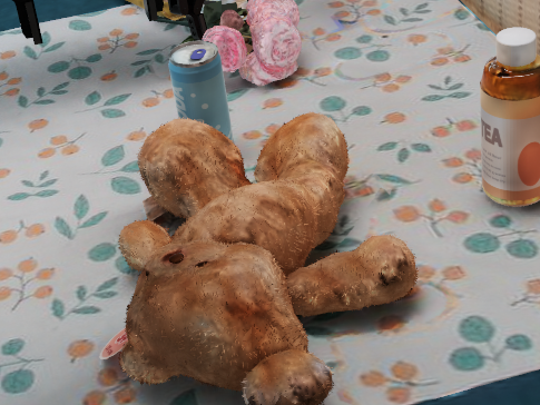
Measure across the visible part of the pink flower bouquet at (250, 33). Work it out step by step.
Real size: about 10.3 cm
Endpoints: (248, 0), (255, 84)
Size in the image = sqrt((255 - 248)^2 + (84 - 0)^2) = 84 px
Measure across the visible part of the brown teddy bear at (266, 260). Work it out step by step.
Real size: about 28.4 cm
Endpoints: (121, 230), (410, 291)
Size in the image = sqrt((410 - 121)^2 + (291 - 230)^2) = 295 px
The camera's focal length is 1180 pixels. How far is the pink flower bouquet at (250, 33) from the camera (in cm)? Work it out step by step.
Distance from the camera = focal length * real size / size in the image = 1180 * 10.3 / 84 = 144.7 cm
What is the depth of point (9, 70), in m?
1.555
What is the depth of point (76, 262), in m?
1.185
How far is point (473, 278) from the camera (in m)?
1.094
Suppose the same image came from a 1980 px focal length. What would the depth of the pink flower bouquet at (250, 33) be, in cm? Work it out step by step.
Distance from the camera = focal length * real size / size in the image = 1980 * 10.3 / 84 = 242.8 cm
